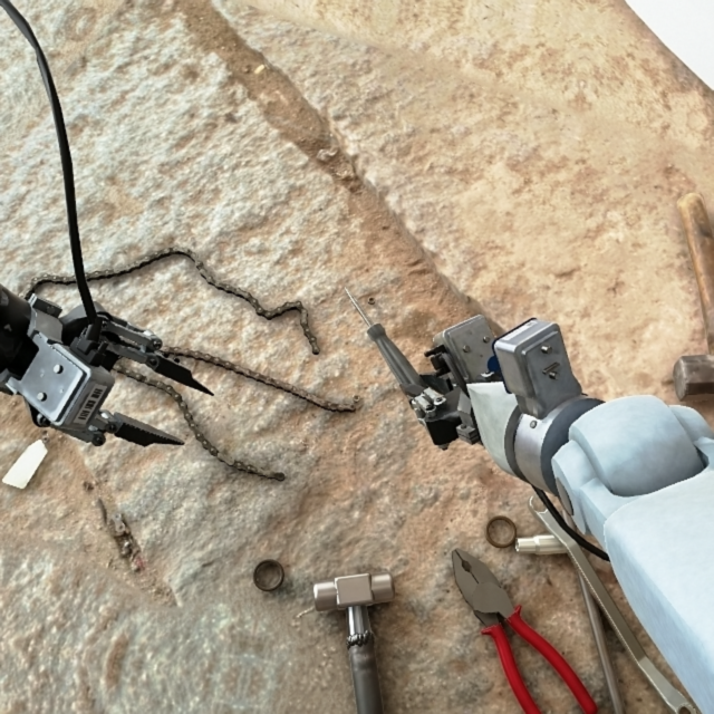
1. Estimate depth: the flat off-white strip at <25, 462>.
It's roughly 86.1 cm from the lens.
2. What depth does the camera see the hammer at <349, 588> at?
78.8 cm from the camera.
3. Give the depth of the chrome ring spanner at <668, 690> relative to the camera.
The depth is 77.7 cm.
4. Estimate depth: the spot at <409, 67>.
The camera is 104.7 cm from the spot at <409, 67>.
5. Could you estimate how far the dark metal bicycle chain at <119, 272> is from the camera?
Looks like 94.4 cm.
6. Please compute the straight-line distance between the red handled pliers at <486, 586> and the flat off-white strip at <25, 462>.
Roughly 50.3 cm in a straight line.
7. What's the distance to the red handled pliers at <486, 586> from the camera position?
The depth is 81.0 cm.
